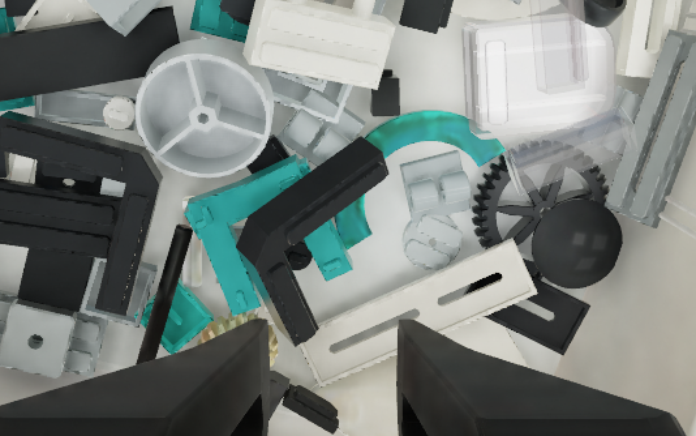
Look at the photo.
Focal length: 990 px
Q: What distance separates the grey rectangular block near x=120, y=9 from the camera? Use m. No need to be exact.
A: 0.22
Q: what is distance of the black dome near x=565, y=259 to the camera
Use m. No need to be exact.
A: 0.26
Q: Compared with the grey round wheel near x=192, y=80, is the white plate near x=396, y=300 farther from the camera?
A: yes
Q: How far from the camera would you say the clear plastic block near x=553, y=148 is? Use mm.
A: 247
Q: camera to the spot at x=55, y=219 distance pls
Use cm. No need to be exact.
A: 25
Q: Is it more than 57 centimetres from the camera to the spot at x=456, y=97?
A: no
